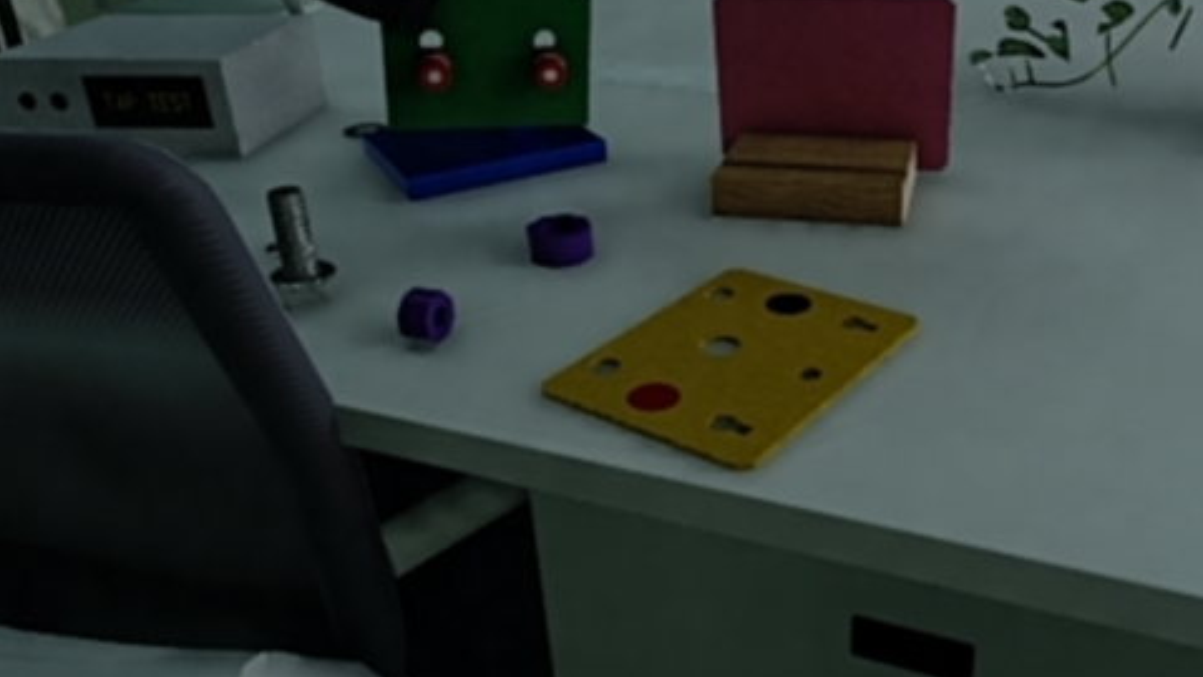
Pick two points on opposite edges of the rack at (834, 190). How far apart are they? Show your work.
Physical size ~ 13.6 cm
Edge pixels: (712, 174), (913, 184)
Apparent size = sqrt((913 - 712)**2 + (184 - 174)**2) = 201 px
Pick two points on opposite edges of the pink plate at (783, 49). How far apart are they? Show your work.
Physical size ~ 17.0 cm
Edge pixels: (717, 75), (953, 83)
Apparent size = sqrt((953 - 717)**2 + (83 - 75)**2) = 236 px
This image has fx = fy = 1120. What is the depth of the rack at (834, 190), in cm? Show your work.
Distance from the camera = focal length * physical size / apparent size = 1120 * 13.6 / 201 = 75.8 cm
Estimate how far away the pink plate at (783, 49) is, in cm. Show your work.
Distance from the camera = focal length * physical size / apparent size = 1120 * 17.0 / 236 = 80.7 cm
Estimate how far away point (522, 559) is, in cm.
90.0
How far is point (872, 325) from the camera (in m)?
0.61
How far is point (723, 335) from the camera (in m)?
0.60
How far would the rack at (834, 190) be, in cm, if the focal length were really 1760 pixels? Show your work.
Distance from the camera = focal length * physical size / apparent size = 1760 * 13.6 / 201 = 119.1 cm
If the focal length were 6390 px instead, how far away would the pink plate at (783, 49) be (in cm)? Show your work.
Distance from the camera = focal length * physical size / apparent size = 6390 * 17.0 / 236 = 460.3 cm
